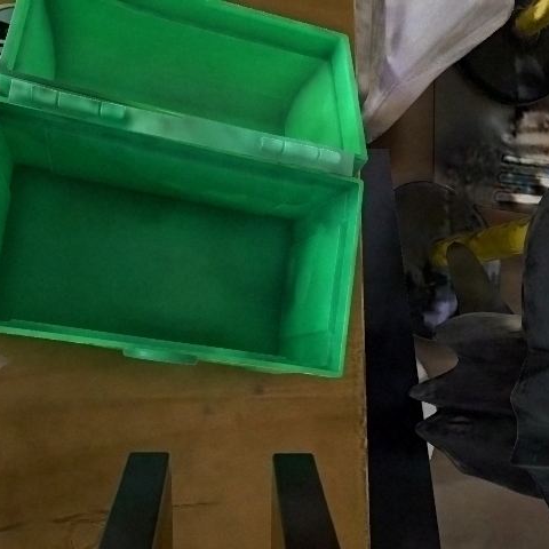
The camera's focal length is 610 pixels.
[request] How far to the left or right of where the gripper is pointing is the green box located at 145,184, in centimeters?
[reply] Left: 3.4 cm.
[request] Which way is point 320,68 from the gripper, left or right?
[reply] Right.
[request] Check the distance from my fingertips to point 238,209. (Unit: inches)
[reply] About 7.3 in.
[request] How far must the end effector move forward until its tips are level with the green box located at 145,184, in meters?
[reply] About 0.162 m.
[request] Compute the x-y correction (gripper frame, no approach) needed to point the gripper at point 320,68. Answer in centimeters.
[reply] Right: 4.4 cm and up: 10.6 cm.
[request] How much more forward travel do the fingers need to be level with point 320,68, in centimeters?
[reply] About 19.6 cm.
